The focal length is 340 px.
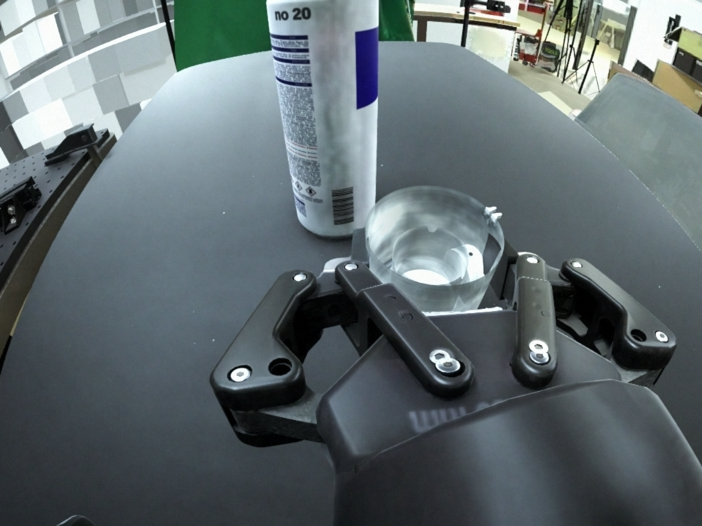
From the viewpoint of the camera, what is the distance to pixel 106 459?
136mm

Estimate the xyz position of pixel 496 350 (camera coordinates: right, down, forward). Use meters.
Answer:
(0.039, 0.023, 0.082)

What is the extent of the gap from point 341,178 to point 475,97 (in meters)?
0.35

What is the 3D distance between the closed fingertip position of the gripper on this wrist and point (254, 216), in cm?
15.0

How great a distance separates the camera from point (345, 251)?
0.24 metres

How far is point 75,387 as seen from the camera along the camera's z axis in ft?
0.53

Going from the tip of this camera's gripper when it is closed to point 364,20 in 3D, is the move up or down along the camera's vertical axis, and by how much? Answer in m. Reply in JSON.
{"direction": "up", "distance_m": 0.107}

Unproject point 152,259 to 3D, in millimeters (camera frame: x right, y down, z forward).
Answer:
(-157, -2, 236)

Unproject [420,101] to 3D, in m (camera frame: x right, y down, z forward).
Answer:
(0.094, -0.219, 0.415)

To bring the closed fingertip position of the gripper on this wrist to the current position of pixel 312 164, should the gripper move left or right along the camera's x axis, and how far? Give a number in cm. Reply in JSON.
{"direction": "left", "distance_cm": 6.0}

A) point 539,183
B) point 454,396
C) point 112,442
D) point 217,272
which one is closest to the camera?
point 454,396

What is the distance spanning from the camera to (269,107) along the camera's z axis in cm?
41.3

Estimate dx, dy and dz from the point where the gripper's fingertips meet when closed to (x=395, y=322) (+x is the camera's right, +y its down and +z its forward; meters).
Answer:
(-0.025, 0.027, -0.084)

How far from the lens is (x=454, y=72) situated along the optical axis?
0.52 metres

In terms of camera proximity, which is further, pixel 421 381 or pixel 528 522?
pixel 421 381

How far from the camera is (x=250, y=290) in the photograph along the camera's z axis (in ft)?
0.71

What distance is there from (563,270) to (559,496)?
10.9 cm

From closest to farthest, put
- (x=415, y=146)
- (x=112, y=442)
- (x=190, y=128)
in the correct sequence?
(x=112, y=442) → (x=415, y=146) → (x=190, y=128)

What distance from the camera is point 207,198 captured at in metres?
0.28

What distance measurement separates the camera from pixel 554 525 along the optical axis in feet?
0.08

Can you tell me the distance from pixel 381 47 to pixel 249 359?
2.444 feet

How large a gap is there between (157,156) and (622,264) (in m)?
0.49

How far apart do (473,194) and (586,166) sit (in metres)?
0.18

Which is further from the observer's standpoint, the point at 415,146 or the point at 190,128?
the point at 190,128

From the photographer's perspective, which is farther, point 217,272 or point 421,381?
point 217,272

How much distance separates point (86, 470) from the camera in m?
0.13

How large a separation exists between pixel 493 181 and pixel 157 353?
0.31 meters
